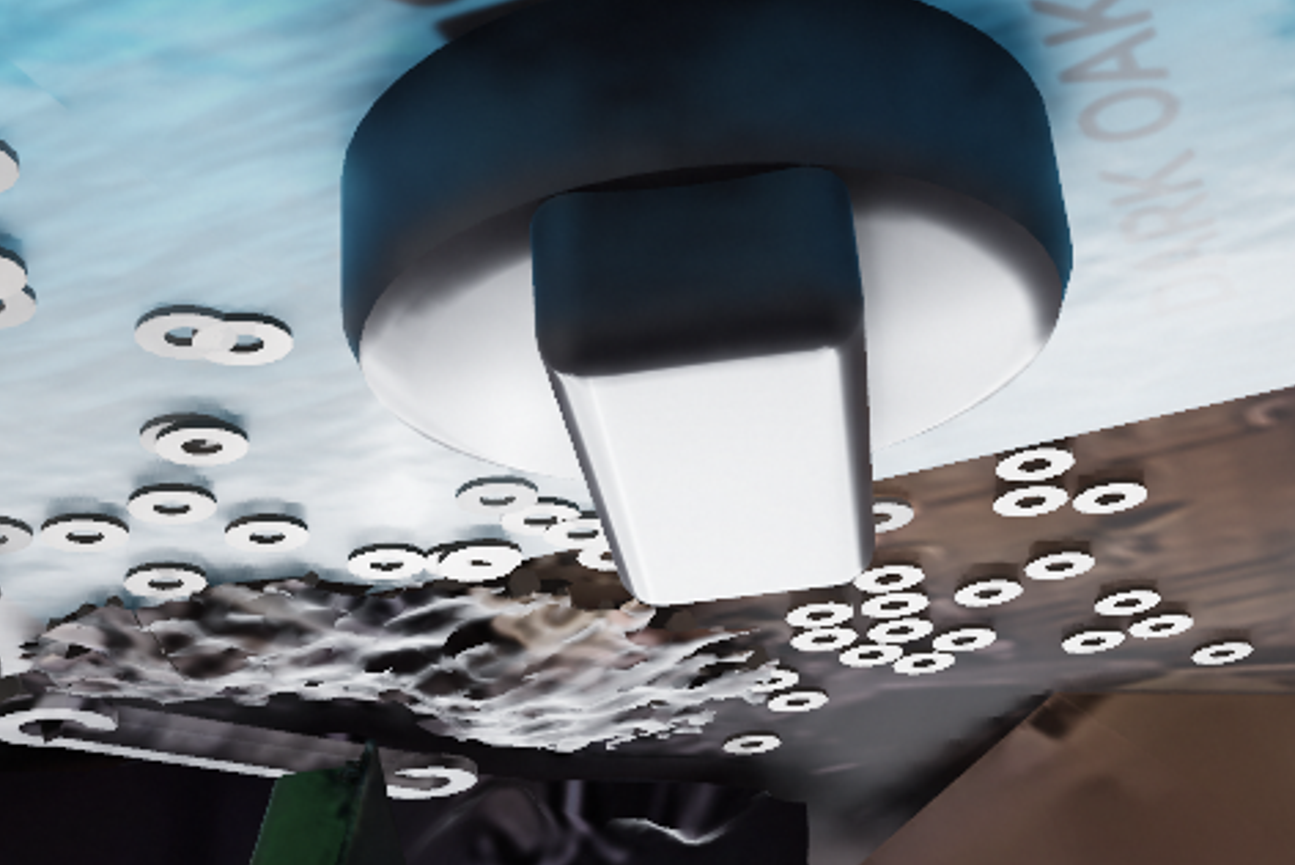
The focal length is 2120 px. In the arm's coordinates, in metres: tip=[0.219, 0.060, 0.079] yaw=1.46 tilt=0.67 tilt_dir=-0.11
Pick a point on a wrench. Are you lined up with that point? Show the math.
Wrench: pixel (201, 740)
Where the gripper would land if lowered straight down: (856, 474)
Offset right in the image ≈ -0.089 m
Offset up in the image ≈ -0.099 m
Image right, in the arm's axes = (cos(yaw), sin(yaw)) = (cos(1.46), sin(1.46)) = (0.111, 0.994)
Image up, in the arm's axes = (-sin(yaw), cos(yaw)) = (-0.994, 0.111)
Move = offset right × image right + offset up × image up = -0.089 × (0.111, 0.994) + (-0.099) × (-0.994, 0.111) = (0.089, -0.099) m
New position = tip + move = (0.219, 0.060) + (0.089, -0.099) = (0.308, -0.039) m
Distance to move = √(0.089² + (-0.099)²) = 0.133 m
Lined up (within 0.02 m)? 0.133 ≥ 0.02, so no
